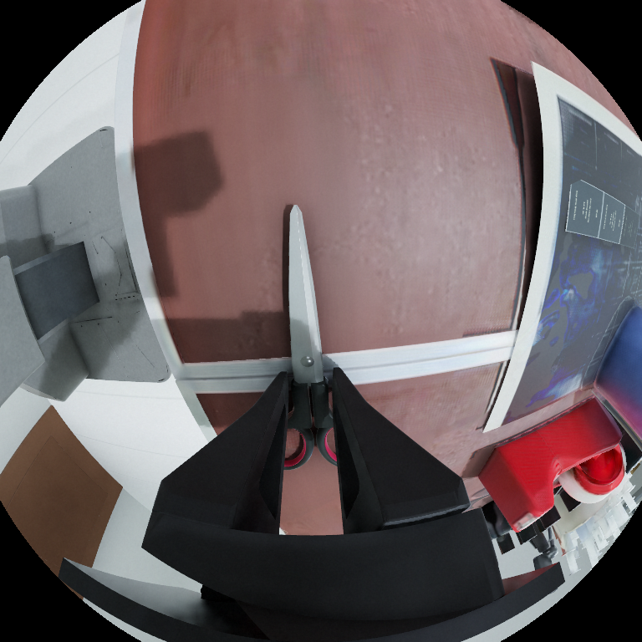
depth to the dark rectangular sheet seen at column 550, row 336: 4.3 inches.
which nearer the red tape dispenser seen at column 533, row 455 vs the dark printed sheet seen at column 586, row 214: The dark printed sheet.
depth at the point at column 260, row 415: 2.8 inches.
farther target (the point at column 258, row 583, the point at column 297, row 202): The point at column 297, row 202.
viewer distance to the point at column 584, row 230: 3.0 inches.
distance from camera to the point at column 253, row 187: 3.1 inches.
